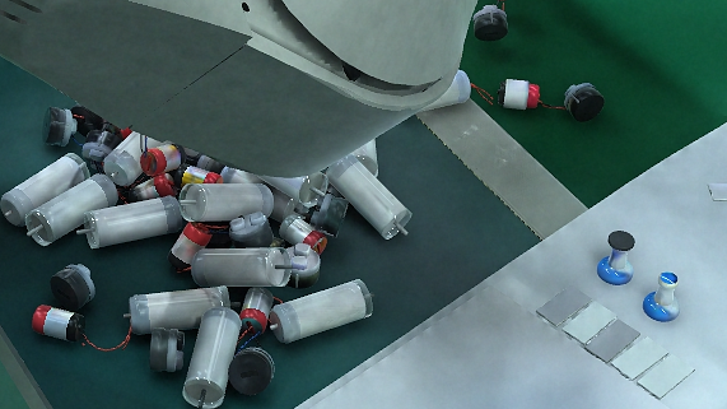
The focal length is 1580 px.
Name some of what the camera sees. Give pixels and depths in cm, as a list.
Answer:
- long flat strip [543, 199]: 92.7 cm
- motor assembly [485, 19]: 101.4 cm
- tube assembly [125, 219]: 86.2 cm

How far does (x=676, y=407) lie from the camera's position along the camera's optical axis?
0.808 meters

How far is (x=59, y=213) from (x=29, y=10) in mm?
429

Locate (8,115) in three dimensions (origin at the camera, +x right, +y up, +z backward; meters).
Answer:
(-0.215, 0.054, -0.952)

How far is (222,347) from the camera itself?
790 mm

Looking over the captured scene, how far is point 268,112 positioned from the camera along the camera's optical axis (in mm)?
495

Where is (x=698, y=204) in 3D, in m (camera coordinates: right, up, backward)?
(0.195, 0.000, -0.930)

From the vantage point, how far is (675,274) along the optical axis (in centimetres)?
88.2

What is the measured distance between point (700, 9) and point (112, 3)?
725mm

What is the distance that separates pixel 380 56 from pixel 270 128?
0.043m

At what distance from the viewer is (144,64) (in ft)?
1.536

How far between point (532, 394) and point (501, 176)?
175mm

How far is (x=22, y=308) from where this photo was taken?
2.726ft

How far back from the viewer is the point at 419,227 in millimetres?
902

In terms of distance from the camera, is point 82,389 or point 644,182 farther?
point 644,182

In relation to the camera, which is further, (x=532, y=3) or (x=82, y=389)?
(x=532, y=3)

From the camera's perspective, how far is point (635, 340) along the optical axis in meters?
0.841

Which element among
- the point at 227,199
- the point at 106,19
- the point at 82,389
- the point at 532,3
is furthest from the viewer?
the point at 532,3
